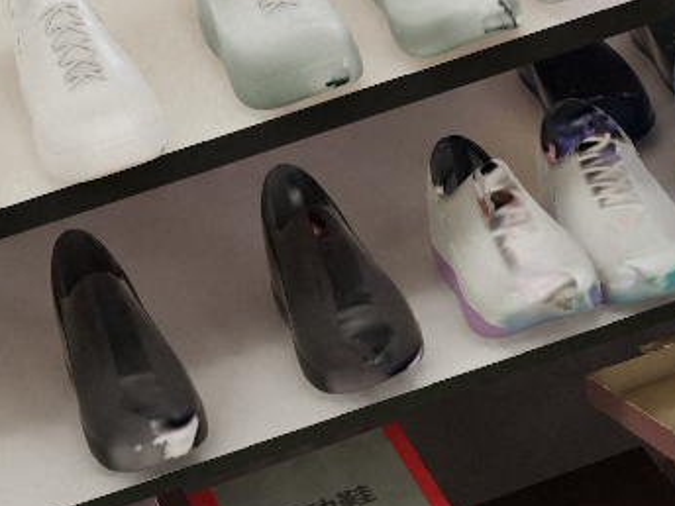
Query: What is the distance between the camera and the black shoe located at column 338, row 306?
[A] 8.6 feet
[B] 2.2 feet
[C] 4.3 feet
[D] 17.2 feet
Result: [A]
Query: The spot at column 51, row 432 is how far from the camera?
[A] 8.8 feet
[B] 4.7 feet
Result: [A]
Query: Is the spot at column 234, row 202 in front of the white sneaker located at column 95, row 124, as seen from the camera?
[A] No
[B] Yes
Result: [A]
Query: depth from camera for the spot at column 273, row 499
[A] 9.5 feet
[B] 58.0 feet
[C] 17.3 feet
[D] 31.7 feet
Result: [A]
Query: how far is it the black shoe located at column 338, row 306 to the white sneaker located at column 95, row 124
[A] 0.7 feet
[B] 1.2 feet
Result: [B]
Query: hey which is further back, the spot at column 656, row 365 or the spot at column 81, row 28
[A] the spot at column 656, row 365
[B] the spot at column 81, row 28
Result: [A]
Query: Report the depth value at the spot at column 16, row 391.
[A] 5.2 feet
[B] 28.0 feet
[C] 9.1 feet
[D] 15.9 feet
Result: [C]
